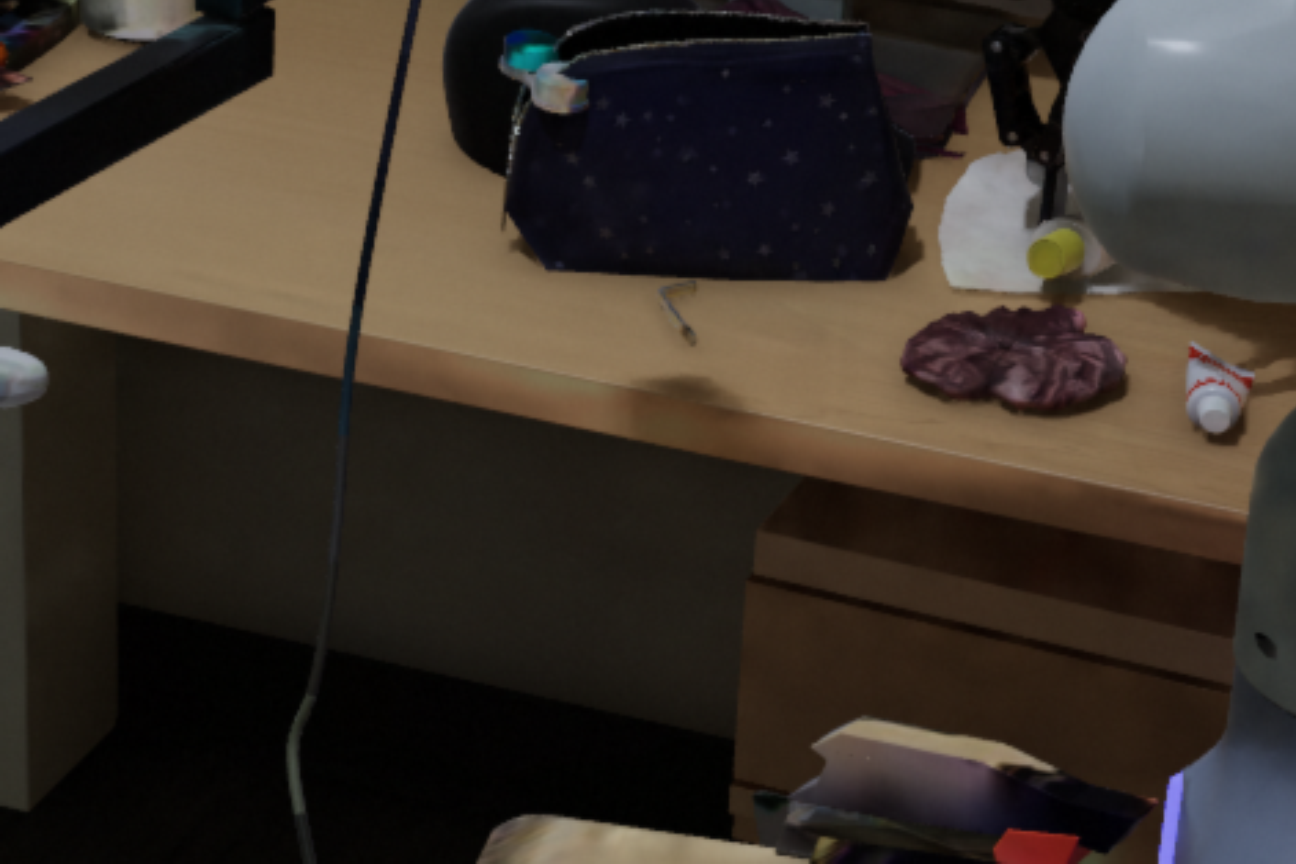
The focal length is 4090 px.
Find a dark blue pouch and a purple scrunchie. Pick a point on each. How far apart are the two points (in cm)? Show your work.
Dark blue pouch: pixel (700, 138), depth ≈ 202.2 cm
Purple scrunchie: pixel (1005, 350), depth ≈ 196.1 cm
Offset across the image ≈ 18.2 cm
Depth offset = 202.2 - 196.1 = 6.1 cm
Total distance = √(offset across the image² + depth offset²) = √(18.2² + 6.1²) = 19.2 cm
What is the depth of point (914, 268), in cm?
208.1
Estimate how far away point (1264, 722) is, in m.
1.383
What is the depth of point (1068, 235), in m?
2.051
